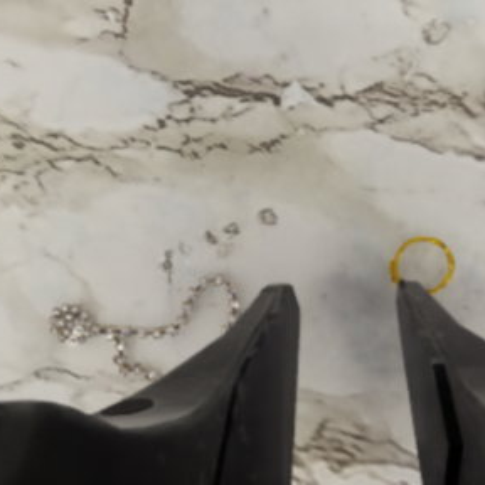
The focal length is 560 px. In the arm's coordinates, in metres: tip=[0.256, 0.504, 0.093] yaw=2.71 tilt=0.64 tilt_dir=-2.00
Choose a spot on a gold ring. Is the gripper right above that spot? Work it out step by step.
Gold ring: pixel (394, 265)
Going straight down, the gripper lands at: (346, 245)
Gap right in the image ~ 0.014 m
Gap up in the image ~ -0.007 m
Image right, in the arm's axes = (cos(yaw), sin(yaw)) = (cos(2.71), sin(2.71)) = (-0.908, 0.418)
Image up, in the arm's axes = (-sin(yaw), cos(yaw)) = (-0.418, -0.908)
Move = gap right * image right + gap up * image up = 0.014 * (-0.908, 0.418) + (-0.007) * (-0.418, -0.908) = (-0.010, 0.012) m
Goal = tip + move = (0.256, 0.504) + (-0.010, 0.012) = (0.246, 0.516) m
Distance to move = sqrt((-0.010)**2 + 0.012**2) = 0.016 m
Lined up (within 0.02 m)? 0.016 < 0.02, so yes
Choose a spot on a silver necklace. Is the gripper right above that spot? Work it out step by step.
Silver necklace: pixel (127, 329)
Going straight down, the gripper lands at: (346, 245)
Gap right in the image ~ -0.073 m
Gap up in the image ~ -0.023 m
Image right, in the arm's axes = (cos(yaw), sin(yaw)) = (cos(2.71), sin(2.71)) = (-0.908, 0.418)
Image up, in the arm's axes = (-sin(yaw), cos(yaw)) = (-0.418, -0.908)
Move = gap right * image right + gap up * image up = -0.073 * (-0.908, 0.418) + (-0.023) * (-0.418, -0.908) = (0.076, -0.010) m
Goal = tip + move = (0.256, 0.504) + (0.076, -0.010) = (0.332, 0.494) m
Distance to move = sqrt(0.076**2 + (-0.010)**2) = 0.077 m
Lined up (within 0.02 m)? 0.077 >= 0.02, so no
